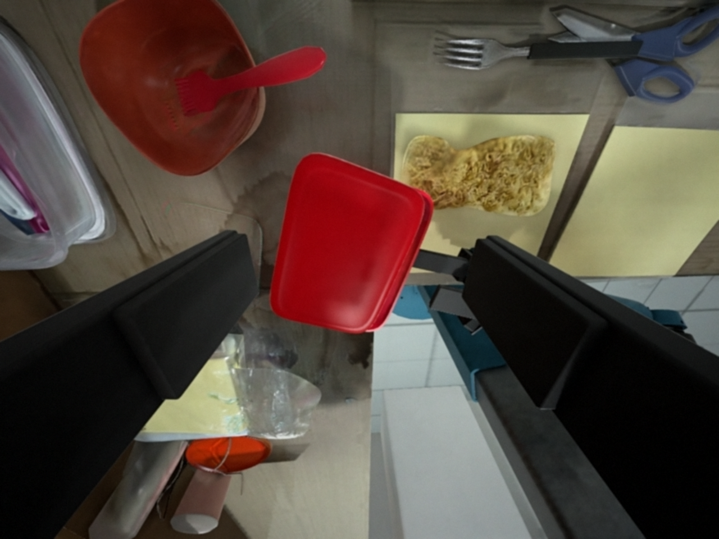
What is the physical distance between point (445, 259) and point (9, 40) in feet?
1.582

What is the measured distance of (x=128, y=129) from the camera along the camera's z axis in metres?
0.212

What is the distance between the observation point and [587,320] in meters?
0.036

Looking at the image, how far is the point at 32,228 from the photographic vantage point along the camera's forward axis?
0.909ft

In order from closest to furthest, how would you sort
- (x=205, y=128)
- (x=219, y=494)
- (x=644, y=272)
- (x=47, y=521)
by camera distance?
(x=47, y=521) < (x=205, y=128) < (x=644, y=272) < (x=219, y=494)

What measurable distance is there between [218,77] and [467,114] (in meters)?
0.275

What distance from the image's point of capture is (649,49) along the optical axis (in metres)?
0.238

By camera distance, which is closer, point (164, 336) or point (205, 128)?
point (164, 336)

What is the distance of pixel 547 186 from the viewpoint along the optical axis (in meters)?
0.302

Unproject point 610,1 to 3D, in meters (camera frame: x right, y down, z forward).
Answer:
(0.244, -0.260, 0.221)

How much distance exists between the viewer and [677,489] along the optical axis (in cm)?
2.8

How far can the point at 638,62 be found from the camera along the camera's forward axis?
24.4 cm

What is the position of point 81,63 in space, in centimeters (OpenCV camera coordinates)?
(-22.5, -16.7, 18.5)

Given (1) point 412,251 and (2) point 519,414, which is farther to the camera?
(2) point 519,414

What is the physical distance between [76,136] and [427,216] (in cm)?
39.5

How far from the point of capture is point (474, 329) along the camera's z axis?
264 mm

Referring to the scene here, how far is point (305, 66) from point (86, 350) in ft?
0.655
